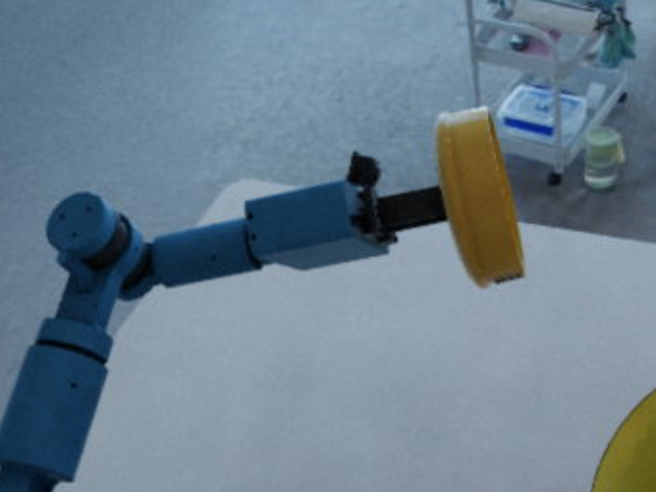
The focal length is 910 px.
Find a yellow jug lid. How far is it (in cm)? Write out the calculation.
Pixel: (477, 176)
Opposite edges: (456, 113), (498, 283)
Apparent size = sqrt((498 - 456)**2 + (283 - 113)**2) = 175 px
Actual size ~ 13.6 cm
Distance = focal length * actual size / apparent size = 910 * 13.6 / 175 = 70.7 cm
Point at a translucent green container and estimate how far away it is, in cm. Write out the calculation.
Pixel: (601, 151)
Opposite edges: (603, 127), (603, 187)
Apparent size = 187 - 127 = 60 px
Actual size ~ 15.3 cm
Distance = focal length * actual size / apparent size = 910 * 15.3 / 60 = 232.1 cm
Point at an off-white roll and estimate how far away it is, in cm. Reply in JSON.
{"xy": [574, 20], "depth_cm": 224.5}
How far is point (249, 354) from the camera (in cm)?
118.8
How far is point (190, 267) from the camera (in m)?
0.786
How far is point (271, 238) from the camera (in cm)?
71.2
